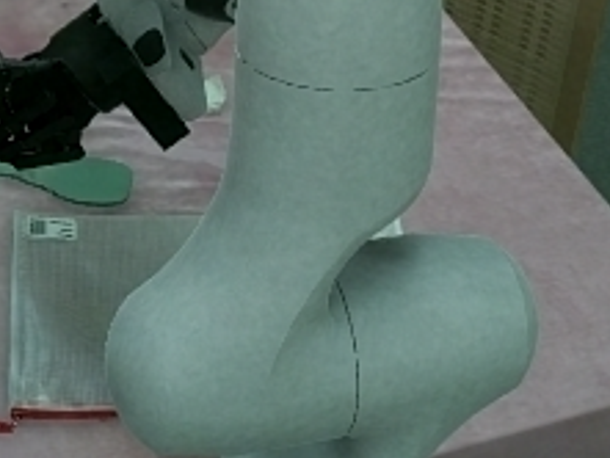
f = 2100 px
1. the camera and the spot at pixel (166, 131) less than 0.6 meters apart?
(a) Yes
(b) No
b
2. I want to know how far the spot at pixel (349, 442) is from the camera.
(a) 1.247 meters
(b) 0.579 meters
a
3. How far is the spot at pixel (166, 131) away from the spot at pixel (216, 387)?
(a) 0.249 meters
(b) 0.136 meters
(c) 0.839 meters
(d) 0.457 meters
d
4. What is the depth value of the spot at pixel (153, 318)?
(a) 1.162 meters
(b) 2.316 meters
a
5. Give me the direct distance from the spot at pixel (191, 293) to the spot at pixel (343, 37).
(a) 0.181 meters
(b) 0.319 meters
a
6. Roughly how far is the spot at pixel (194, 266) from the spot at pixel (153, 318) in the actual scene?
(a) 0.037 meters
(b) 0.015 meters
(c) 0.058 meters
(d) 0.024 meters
a
